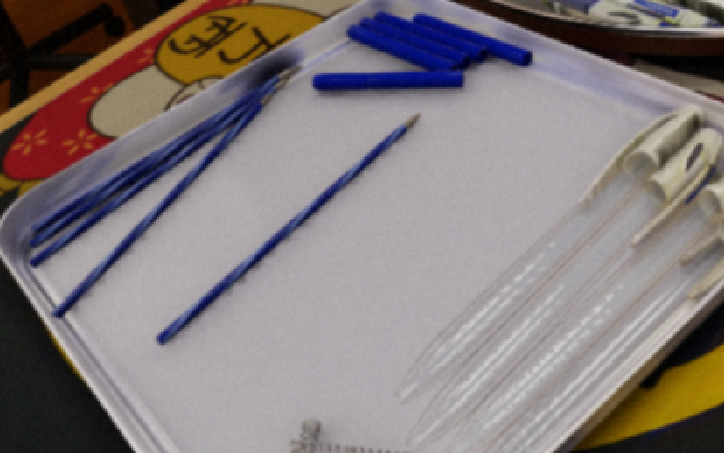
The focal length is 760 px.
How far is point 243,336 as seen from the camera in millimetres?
205

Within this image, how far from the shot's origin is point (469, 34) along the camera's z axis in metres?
0.283

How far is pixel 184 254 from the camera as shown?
233 millimetres

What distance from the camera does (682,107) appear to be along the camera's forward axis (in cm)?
22.7

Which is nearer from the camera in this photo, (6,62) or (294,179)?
(294,179)

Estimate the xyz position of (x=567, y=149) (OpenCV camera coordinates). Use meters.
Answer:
(0.064, -0.024, 0.235)

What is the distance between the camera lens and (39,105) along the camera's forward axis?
0.329 metres

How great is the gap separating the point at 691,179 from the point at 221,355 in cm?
13.7

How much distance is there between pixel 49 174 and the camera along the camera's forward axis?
285 millimetres

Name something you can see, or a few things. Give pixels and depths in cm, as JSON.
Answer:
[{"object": "blue ink refill", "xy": [249, 97], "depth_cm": 28.4}, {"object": "empty pen barrel", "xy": [702, 149], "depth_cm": 21.1}, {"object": "blue plunger", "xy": [338, 81], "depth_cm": 27.8}]

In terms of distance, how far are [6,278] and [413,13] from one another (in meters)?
0.182

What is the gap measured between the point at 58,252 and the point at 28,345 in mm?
35

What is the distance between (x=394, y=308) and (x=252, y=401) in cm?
4.4

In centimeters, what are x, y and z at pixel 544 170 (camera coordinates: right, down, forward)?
(5.6, -1.7, 23.0)

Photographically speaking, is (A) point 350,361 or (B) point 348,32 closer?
(A) point 350,361

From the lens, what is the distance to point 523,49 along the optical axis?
268 mm

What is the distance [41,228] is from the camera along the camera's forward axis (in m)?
0.253

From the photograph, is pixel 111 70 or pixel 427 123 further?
pixel 111 70
